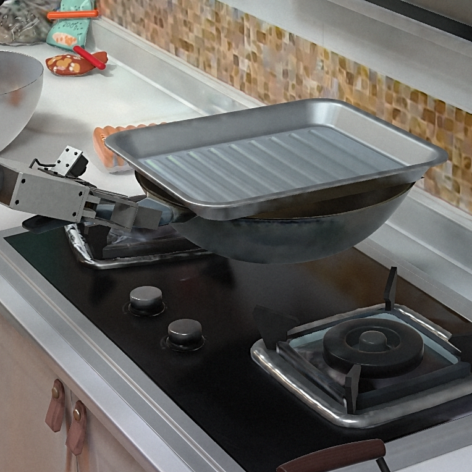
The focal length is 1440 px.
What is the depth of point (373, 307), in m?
1.825
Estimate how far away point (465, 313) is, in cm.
182.0
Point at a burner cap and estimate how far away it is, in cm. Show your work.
Location: (396, 343)
Edge pixels: (322, 348), (423, 348)
Size in the image = 423 − 322 = 101 px
Physical size ≈ 11.7 cm
Distance = focal length × physical size / size in the image = 1440 × 11.7 / 101 = 166.8 cm
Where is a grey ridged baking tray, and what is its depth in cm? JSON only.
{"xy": [318, 159], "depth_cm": 179.4}
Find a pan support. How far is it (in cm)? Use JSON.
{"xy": [273, 322], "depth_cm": 173.0}
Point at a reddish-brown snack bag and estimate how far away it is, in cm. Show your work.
Location: (62, 67)
Edge pixels: (47, 67), (106, 53)
Size in the image = √((106 − 47)² + (67 − 53)²) = 61 px
Physical size ≈ 11.8 cm
Distance = focal length × physical size / size in the image = 1440 × 11.8 / 61 = 278.6 cm
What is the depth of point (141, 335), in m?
1.808
